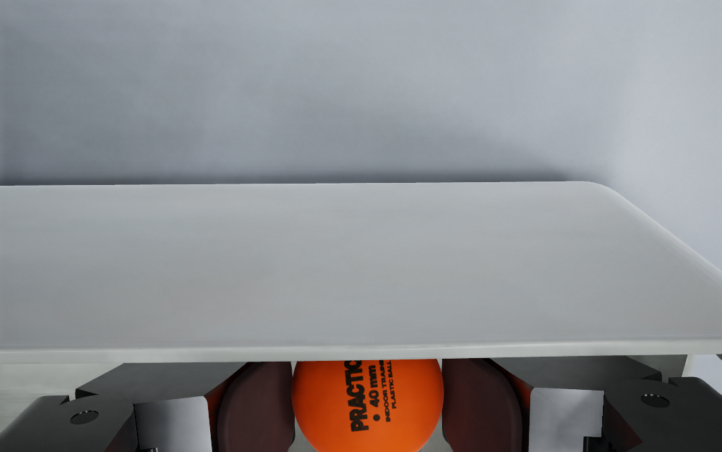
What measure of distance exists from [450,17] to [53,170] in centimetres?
13.0

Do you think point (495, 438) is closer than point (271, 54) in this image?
Yes

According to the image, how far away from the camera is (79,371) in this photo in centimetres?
20.6

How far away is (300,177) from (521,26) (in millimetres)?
79

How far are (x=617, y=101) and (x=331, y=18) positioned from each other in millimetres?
88

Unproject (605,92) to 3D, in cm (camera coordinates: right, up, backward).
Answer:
(7.3, 4.0, -17.2)

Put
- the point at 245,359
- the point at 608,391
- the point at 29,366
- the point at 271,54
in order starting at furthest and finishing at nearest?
1. the point at 29,366
2. the point at 271,54
3. the point at 608,391
4. the point at 245,359

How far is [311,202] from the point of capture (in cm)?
15.3

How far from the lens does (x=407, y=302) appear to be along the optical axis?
10.4 centimetres

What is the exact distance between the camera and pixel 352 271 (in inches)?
4.55

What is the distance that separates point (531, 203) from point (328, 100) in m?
0.067

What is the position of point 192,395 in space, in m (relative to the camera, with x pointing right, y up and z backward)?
(-0.035, -0.035, -0.119)

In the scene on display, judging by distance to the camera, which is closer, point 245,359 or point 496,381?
point 245,359

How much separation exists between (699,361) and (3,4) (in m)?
0.256

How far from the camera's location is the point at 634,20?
164mm

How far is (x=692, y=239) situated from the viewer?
7.56 inches

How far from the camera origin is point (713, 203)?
187 mm

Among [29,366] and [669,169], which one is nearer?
[669,169]

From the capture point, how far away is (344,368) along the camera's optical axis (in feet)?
0.447

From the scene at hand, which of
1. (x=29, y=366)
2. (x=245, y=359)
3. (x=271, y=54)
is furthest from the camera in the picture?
(x=29, y=366)

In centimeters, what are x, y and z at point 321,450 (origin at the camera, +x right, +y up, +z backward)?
(-1.0, -5.5, -14.1)

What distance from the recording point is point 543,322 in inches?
3.82

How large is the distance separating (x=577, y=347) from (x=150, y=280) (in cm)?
7.9
